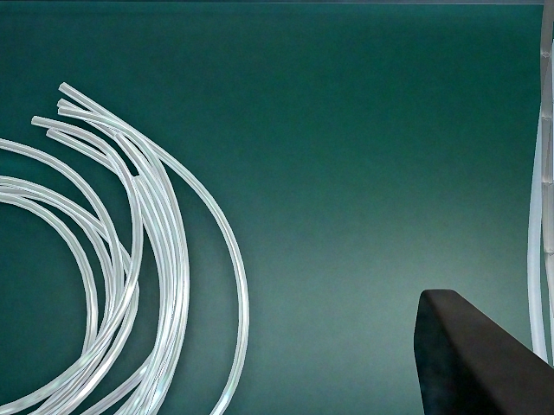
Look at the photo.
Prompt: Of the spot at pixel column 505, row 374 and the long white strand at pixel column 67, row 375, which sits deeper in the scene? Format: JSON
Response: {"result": "long white strand at pixel column 67, row 375"}

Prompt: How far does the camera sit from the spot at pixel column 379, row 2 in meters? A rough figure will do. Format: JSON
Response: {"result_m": 0.32}

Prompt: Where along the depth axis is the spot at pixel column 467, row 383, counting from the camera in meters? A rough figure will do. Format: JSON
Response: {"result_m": 0.06}

